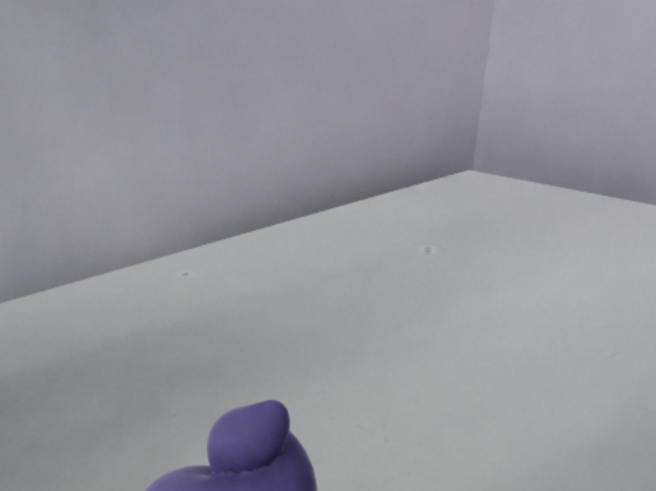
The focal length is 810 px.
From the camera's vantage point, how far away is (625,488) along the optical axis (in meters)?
0.259

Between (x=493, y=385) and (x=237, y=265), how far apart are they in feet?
0.537

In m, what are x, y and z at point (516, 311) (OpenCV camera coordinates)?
(0.085, 0.032, 0.391)

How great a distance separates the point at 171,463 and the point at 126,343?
0.093m

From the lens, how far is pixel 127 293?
15.11 inches

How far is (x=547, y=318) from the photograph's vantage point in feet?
1.264

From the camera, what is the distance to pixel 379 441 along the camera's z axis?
0.273 m

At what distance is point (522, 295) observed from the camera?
0.411m

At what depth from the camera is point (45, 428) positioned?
0.262 metres

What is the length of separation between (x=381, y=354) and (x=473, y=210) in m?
0.240

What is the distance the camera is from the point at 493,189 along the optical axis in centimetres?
61.2

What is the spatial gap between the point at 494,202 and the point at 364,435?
332mm

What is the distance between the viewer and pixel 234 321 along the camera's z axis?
36.0 cm

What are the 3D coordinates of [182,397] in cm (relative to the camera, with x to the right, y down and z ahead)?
(-5.4, 5.7, 29.0)

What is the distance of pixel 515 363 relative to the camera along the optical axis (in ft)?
1.110

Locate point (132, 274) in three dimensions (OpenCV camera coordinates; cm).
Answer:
(-10.2, 1.5, 40.8)

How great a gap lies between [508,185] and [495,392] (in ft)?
1.099
